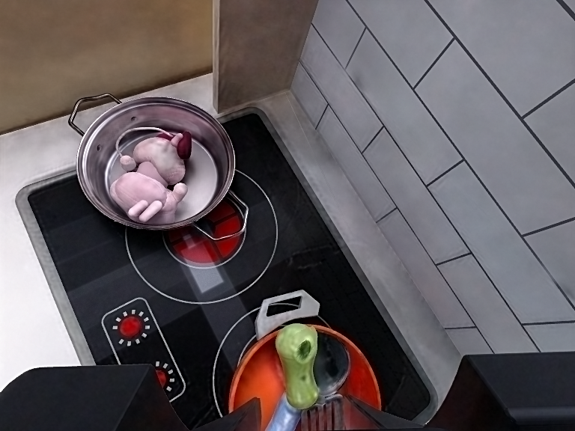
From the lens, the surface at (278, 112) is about 295 mm away.
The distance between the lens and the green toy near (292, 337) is 176 mm.
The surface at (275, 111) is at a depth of 294 mm.
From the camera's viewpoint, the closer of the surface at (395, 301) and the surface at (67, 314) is the surface at (67, 314).
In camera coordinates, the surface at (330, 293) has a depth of 246 mm.
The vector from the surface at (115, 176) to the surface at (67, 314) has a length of 94 mm.
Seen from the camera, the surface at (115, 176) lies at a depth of 241 mm.
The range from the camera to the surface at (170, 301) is 223 mm.
